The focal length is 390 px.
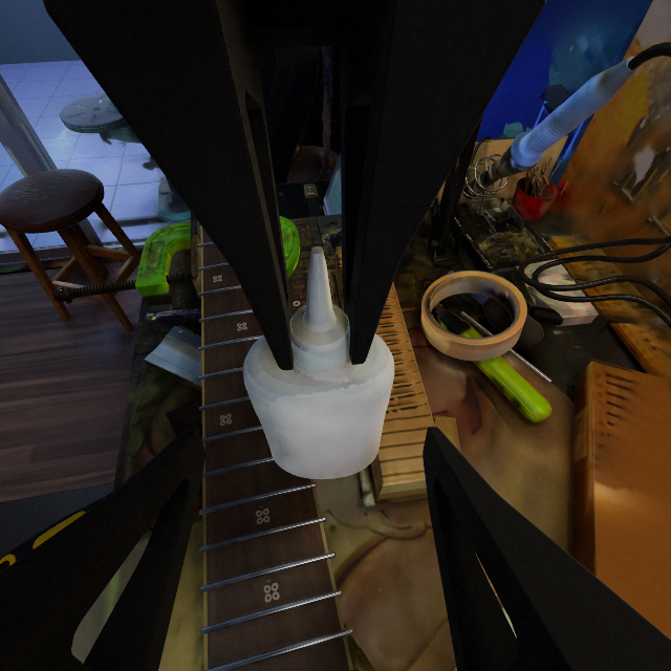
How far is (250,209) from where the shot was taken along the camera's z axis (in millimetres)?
64

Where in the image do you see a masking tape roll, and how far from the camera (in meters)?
(449,288), 0.395 meters

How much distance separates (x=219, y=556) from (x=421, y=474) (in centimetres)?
14.4

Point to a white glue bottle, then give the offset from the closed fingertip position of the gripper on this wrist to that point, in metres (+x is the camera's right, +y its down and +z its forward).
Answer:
(349, 420), offset (0.011, -0.008, -0.008)

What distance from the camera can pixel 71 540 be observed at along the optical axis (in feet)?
0.245

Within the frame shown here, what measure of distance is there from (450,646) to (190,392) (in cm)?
26.3

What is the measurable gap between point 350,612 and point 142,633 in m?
0.198

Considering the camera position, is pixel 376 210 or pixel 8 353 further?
pixel 8 353

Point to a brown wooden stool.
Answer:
(63, 195)

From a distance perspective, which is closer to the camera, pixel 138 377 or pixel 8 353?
pixel 138 377

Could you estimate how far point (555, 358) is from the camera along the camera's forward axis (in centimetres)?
38.8

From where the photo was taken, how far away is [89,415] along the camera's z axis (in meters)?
1.295

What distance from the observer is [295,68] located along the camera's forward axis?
73.9cm

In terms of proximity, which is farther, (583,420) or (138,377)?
(138,377)

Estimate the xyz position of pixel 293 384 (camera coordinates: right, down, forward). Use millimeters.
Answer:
(-11, 13, 103)

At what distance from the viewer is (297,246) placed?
437 mm

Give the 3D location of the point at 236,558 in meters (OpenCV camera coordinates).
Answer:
(-0.044, 0.098, 0.171)

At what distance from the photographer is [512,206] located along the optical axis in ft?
1.718

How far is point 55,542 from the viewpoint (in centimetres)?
7.4

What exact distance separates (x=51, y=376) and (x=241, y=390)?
4.950 feet

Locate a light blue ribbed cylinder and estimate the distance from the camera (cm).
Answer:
[529,149], 35.7 cm
